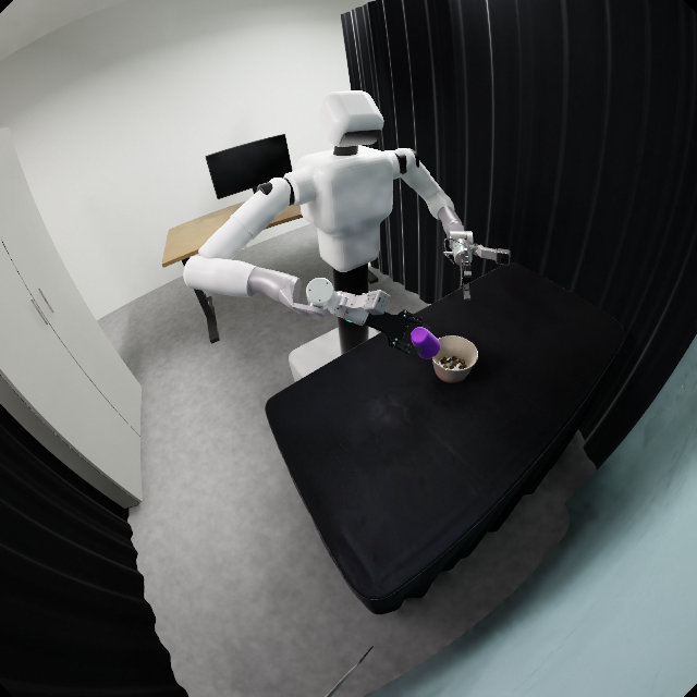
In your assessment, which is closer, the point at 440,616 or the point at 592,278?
the point at 440,616

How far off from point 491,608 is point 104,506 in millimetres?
1765

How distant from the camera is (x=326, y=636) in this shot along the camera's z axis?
0.93m

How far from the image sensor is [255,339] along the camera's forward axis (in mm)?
2264

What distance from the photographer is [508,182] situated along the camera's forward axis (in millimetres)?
1268

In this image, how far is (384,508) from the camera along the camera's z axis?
64.7 centimetres

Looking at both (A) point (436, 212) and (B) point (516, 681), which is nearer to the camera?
(B) point (516, 681)

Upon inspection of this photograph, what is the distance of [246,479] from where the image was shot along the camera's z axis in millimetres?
1488

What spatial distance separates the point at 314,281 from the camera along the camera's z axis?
717mm

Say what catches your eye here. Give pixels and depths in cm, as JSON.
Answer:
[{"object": "purple cup", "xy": [427, 339], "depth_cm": 75.4}, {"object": "white bowl", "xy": [471, 352], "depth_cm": 87.4}]

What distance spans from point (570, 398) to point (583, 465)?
0.85 meters

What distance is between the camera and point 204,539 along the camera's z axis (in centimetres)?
126.2

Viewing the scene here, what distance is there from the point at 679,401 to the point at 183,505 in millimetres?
2051

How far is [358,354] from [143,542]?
143.4 cm

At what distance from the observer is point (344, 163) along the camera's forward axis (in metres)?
0.80

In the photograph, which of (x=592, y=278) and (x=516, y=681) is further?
(x=592, y=278)

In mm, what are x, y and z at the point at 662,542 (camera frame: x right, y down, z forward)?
(466, 288, 273)

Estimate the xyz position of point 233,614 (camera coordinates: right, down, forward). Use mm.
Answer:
(-471, 1092, 1003)
